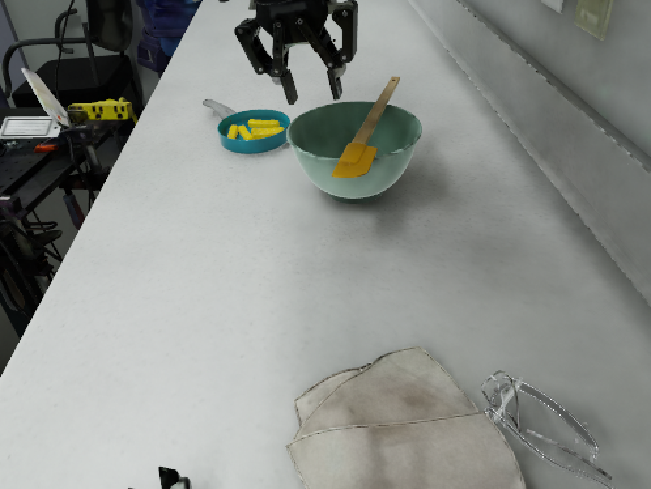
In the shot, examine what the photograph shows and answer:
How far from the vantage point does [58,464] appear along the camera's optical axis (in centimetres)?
41.7

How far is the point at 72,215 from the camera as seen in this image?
0.97 metres

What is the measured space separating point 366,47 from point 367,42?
0.04 meters

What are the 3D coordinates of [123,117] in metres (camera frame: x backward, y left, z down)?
(-0.970, 0.370, -0.234)

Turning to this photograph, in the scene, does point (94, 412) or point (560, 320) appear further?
point (560, 320)

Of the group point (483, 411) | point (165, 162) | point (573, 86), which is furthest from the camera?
point (165, 162)

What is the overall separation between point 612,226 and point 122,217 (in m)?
0.58

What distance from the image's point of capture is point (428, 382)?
448 mm

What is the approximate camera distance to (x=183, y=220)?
0.68 metres

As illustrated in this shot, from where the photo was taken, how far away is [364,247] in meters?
0.61

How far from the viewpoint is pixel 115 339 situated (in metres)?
0.52

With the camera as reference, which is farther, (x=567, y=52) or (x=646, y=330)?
(x=567, y=52)

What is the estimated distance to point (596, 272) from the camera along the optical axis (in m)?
0.56

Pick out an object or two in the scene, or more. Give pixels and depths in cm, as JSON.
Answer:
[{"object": "orange spatula", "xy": [360, 156], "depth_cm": 58.5}, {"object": "blue pan", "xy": [259, 144], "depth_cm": 79.3}]

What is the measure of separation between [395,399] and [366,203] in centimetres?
30.7

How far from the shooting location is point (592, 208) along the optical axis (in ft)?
2.06

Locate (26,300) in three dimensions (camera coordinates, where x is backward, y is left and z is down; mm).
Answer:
(-915, 511, 95)

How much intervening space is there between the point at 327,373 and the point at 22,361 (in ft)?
0.94
